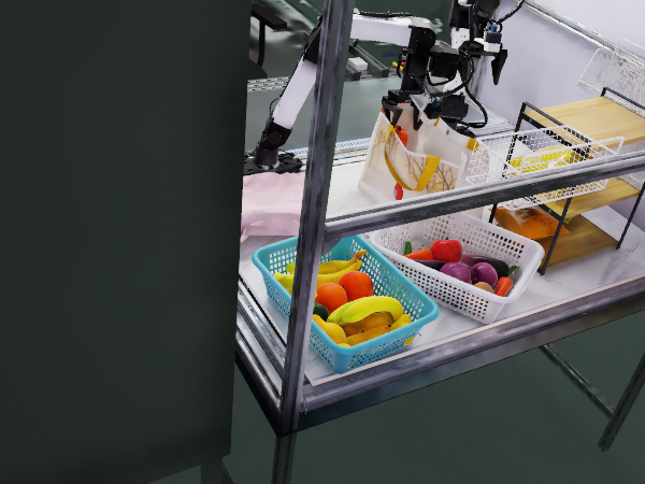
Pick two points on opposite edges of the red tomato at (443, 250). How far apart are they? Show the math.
Real size ≈ 7.4 cm
Edges: (430, 250), (461, 250)
Size in pixels = 461 - 430 = 31 px
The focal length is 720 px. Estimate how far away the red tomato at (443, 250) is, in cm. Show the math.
Distance from the camera = focal length · real size / size in pixels = 720 · 7.4 / 31 = 171.9 cm
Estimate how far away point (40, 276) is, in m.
0.90
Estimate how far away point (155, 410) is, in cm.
114.2
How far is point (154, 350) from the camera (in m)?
1.07
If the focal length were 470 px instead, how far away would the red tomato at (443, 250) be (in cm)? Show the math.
Distance from the camera = focal length · real size / size in pixels = 470 · 7.4 / 31 = 112.2 cm
